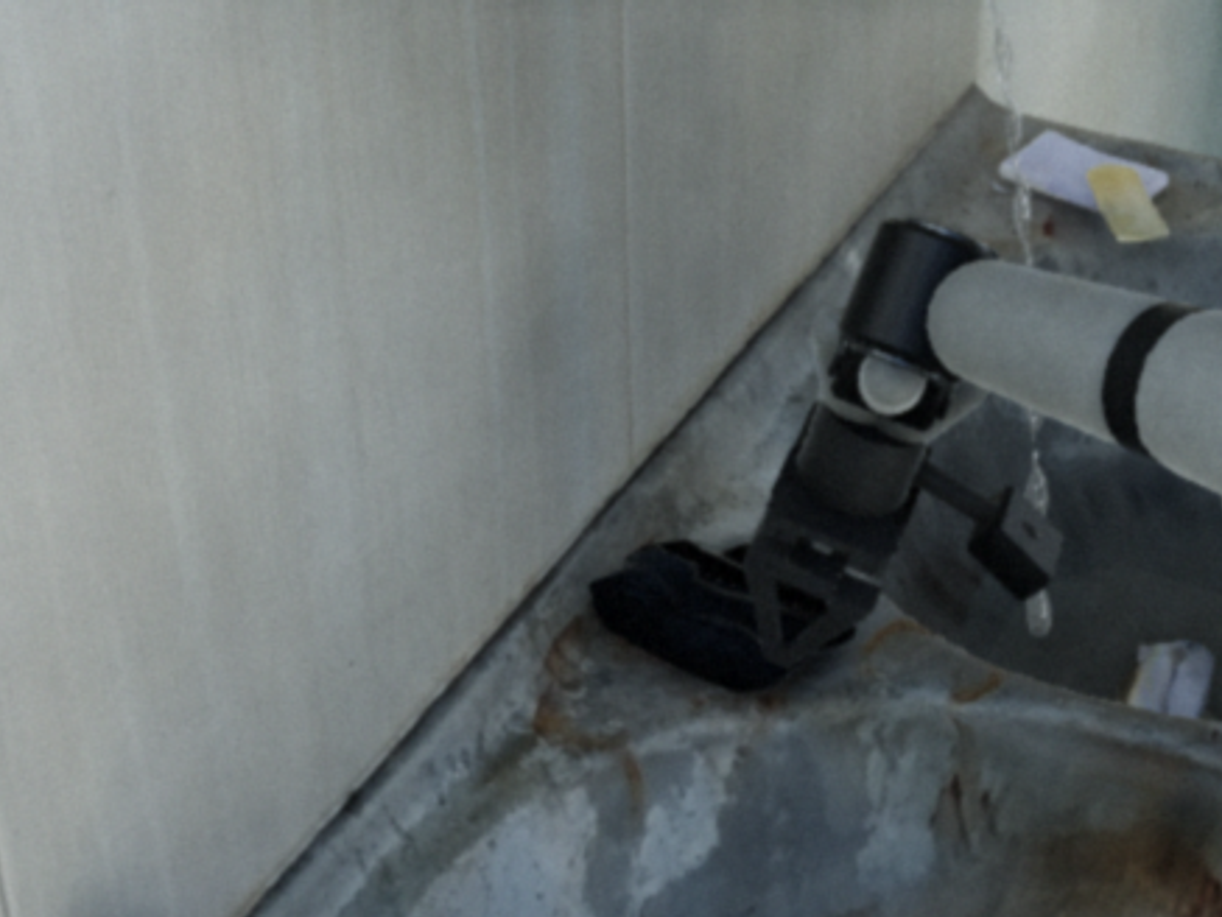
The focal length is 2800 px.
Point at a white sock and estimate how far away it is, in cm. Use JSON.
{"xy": [1178, 677], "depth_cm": 181.0}
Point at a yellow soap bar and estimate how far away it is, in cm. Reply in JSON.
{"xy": [1125, 213], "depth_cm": 186.2}
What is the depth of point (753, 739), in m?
1.50
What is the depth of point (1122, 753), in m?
1.47
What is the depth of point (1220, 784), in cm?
145.8
